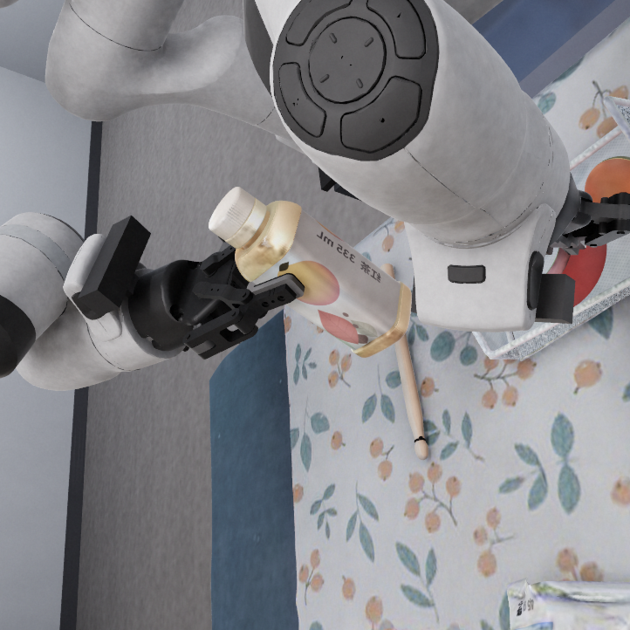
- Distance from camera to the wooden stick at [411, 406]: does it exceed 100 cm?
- no
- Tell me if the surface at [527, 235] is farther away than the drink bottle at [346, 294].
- no
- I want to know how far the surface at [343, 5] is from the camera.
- about 26.7 cm
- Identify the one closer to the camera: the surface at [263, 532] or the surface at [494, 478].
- the surface at [494, 478]
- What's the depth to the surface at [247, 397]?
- about 107.1 cm
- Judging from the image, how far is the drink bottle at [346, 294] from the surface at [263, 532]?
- about 51.1 cm
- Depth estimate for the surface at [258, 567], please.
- about 95.0 cm
